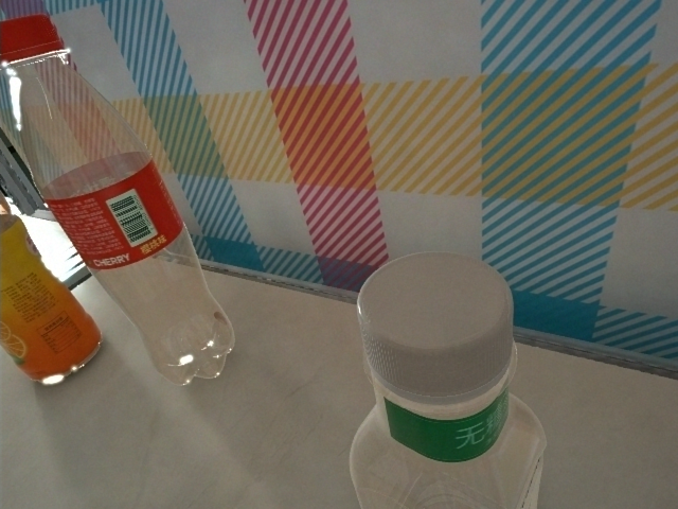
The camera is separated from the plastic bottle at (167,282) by 10.2 in.
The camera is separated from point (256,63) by 13.5 in.
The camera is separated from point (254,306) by 14.8 in.
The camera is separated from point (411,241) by 14.7 in.
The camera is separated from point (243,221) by 18.8 in.
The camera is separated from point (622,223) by 10.9 in.
